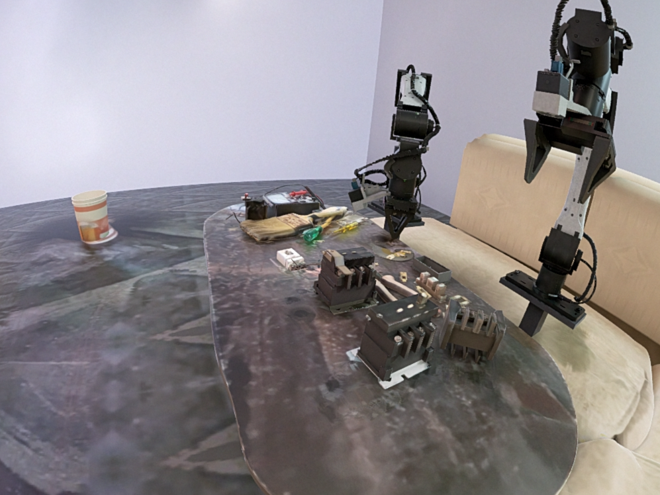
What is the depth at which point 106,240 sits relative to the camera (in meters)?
1.764

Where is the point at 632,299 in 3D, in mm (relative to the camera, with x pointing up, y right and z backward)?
(-164, 935, -648)

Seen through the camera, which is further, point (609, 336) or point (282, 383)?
point (609, 336)

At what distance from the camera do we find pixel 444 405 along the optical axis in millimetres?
324

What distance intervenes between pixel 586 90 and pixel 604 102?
3.3cm

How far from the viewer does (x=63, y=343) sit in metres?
0.897

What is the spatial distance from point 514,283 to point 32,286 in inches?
82.37

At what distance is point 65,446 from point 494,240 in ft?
5.406

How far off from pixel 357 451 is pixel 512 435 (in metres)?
0.182

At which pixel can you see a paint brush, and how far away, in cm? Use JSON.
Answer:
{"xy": [264, 229], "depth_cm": 71.4}

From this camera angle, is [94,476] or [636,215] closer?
[94,476]

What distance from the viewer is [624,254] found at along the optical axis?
0.672 metres

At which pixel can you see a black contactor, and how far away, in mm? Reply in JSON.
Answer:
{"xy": [402, 336], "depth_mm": 339}

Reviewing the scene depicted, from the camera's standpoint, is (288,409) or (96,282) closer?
(288,409)

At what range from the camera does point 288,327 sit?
44.3cm

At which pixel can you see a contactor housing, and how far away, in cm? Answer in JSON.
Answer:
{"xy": [455, 328], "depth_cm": 39.3}

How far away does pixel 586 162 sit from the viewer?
1.499 ft

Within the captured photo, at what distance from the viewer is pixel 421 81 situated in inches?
26.91

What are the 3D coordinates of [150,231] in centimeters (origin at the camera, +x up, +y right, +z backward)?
(10.7, -125.5, -196.4)

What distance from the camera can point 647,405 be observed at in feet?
1.179
